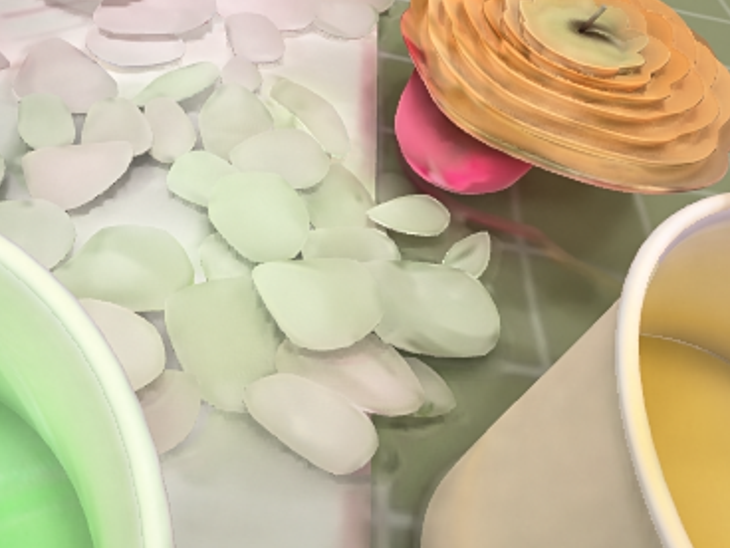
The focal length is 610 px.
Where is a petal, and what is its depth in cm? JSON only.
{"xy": [312, 415], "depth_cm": 14.1}
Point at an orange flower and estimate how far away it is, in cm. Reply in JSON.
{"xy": [637, 86], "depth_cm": 16.1}
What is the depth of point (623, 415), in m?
0.062
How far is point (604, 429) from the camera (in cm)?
7.0
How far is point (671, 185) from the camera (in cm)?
15.3
